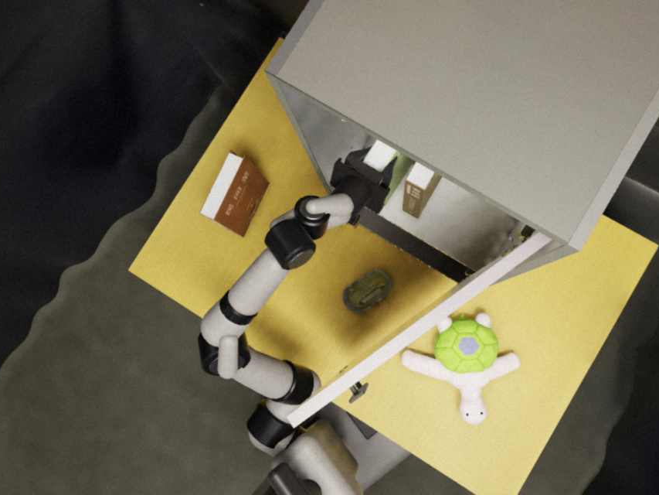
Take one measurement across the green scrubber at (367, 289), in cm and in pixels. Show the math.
Physical size ≈ 13.9 cm
Opposite edges: (345, 305), (388, 276)
Size in the image = √((388 - 345)² + (305 - 276)²) = 52 px
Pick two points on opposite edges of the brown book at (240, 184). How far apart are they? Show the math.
Physical size ≈ 17.3 cm
Opposite edges: (221, 225), (251, 162)
Size in the image = √((251 - 221)² + (225 - 162)²) = 70 px
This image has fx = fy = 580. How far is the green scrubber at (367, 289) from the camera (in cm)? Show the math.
Distance from the camera = focal length × physical size / size in the image = 580 × 13.9 / 52 = 155.0 cm
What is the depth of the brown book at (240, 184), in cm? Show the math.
Distance from the camera = focal length × physical size / size in the image = 580 × 17.3 / 70 = 143.3 cm
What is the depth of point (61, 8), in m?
1.506
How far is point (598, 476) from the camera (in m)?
2.103
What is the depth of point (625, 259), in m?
1.517
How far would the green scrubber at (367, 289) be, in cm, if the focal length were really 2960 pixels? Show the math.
Distance from the camera = focal length × physical size / size in the image = 2960 × 13.9 / 52 = 791.2 cm
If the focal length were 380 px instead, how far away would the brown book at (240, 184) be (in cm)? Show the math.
Distance from the camera = focal length × physical size / size in the image = 380 × 17.3 / 70 = 93.9 cm
